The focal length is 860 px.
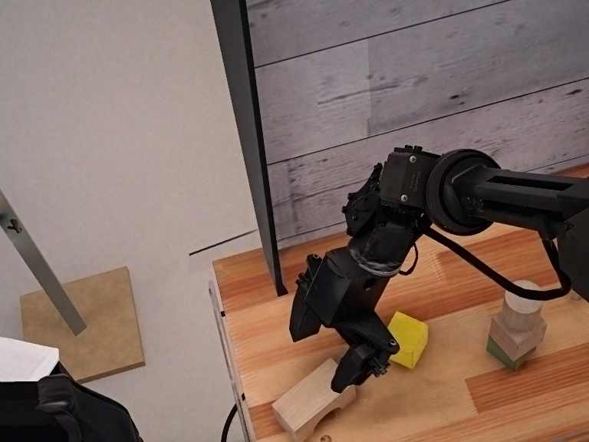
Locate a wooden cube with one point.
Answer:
(513, 346)

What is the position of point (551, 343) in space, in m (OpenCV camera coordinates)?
(0.209, 0.099, 0.700)

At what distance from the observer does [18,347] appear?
804mm

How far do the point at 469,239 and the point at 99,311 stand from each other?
30.58 inches

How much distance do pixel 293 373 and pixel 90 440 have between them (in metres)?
0.186

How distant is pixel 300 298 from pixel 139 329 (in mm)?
769

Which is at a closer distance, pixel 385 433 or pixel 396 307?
pixel 385 433

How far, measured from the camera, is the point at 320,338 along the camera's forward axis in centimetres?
72.4

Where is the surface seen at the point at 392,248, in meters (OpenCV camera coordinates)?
(0.065, 0.018, 0.573)

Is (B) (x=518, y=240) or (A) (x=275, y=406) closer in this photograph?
(A) (x=275, y=406)

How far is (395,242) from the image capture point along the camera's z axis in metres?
0.570

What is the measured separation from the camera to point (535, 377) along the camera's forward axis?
0.685 meters

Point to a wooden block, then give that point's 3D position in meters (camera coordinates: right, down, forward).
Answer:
(292,405), at (-0.001, 0.142, 0.661)

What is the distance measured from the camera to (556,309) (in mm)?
716

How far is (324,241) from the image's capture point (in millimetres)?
779

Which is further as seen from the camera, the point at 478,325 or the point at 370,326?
the point at 478,325

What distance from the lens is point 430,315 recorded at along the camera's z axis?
725 mm

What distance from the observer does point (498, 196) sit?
42.0 centimetres

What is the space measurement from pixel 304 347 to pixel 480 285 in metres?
0.160
